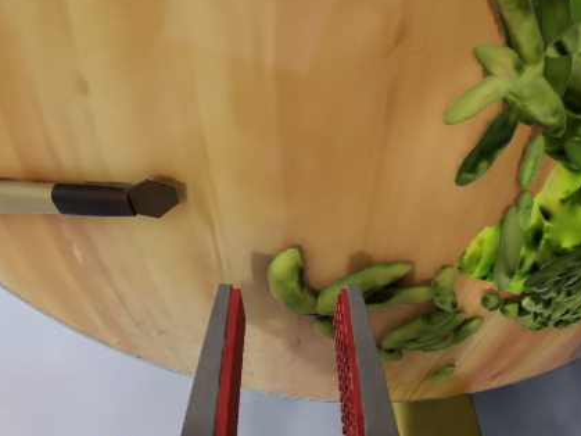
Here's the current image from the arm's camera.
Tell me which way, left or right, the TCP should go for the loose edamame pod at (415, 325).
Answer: right
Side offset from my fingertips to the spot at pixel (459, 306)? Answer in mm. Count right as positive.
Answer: 100
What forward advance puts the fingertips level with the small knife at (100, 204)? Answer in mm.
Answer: 20
